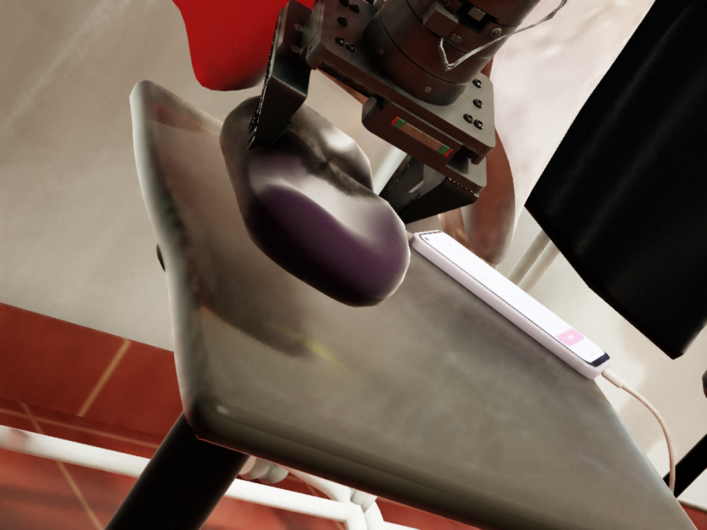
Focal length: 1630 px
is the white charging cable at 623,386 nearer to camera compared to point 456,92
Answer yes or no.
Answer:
no
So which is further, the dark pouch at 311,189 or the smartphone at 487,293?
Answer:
the smartphone
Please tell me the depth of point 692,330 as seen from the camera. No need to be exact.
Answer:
1.53 meters
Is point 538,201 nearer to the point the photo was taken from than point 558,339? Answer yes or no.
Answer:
no
